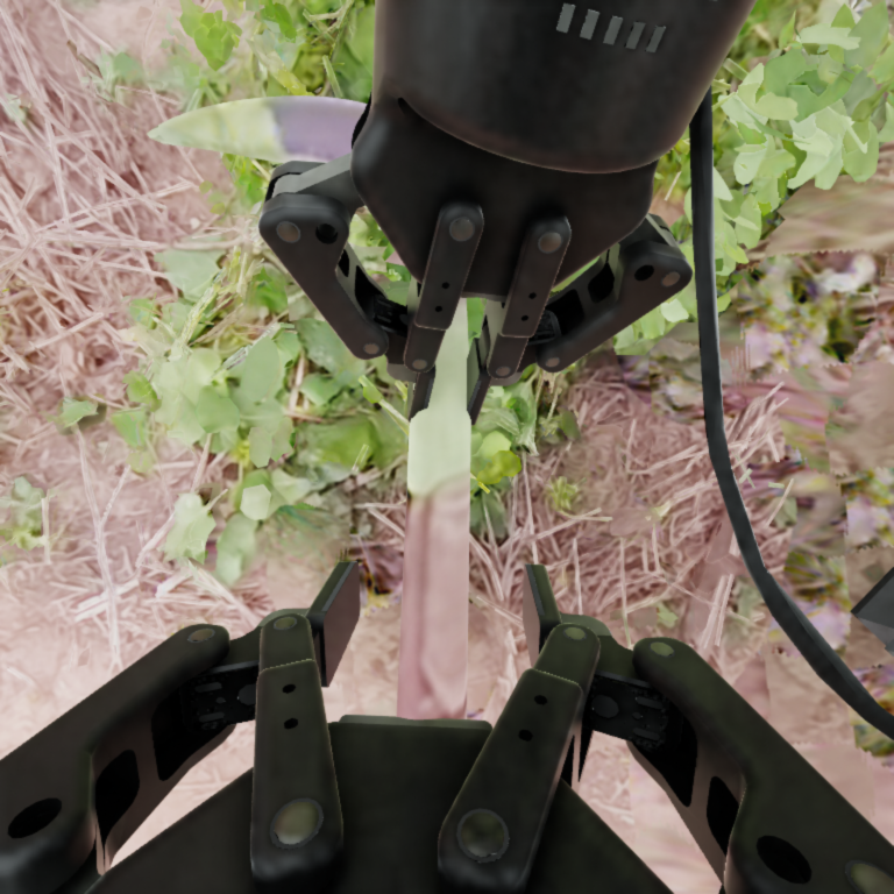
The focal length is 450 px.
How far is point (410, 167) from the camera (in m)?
0.112
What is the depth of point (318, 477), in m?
0.516
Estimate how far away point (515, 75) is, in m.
0.078
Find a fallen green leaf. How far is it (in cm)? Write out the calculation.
Position in the image: (192, 537)
Endpoints: (186, 563), (197, 490)
Apparent size = sqrt((197 - 186)**2 + (563 - 490)**2) = 74 px
Actual size ~ 8.2 cm
Depth = focal length * actual size / apparent size = 450 * 8.2 / 74 = 49.9 cm
